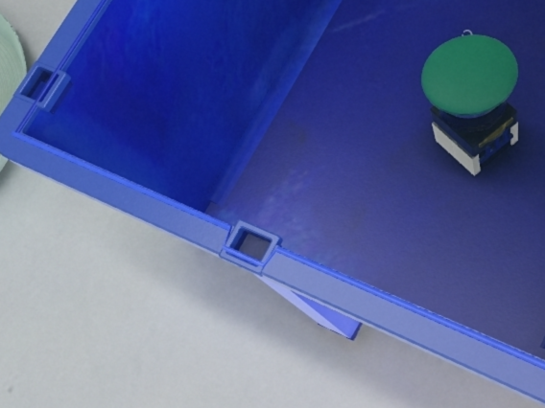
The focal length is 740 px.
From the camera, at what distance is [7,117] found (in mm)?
304

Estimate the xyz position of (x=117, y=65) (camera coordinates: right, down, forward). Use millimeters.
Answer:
(-68, -61, 329)

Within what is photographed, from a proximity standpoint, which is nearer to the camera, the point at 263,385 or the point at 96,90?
the point at 96,90

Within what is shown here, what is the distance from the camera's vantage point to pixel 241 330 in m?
0.418

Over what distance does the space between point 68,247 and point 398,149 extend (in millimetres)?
214

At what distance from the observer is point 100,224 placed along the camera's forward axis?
1.537 ft

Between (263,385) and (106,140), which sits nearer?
(106,140)

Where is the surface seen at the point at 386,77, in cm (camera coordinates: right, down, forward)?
(6.5, -7.3, 42.3)

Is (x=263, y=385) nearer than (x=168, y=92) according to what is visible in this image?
No

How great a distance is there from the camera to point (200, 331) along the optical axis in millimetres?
425

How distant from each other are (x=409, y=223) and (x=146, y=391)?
174 mm

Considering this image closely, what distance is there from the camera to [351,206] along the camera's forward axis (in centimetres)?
40.4

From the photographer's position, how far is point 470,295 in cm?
36.9

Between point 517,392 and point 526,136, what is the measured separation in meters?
0.203

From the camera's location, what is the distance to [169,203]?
0.268 metres

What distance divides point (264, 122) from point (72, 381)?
0.614 ft

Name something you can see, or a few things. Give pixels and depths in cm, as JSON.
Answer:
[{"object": "green button", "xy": [462, 113], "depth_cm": 32.2}]

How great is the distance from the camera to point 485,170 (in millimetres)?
388
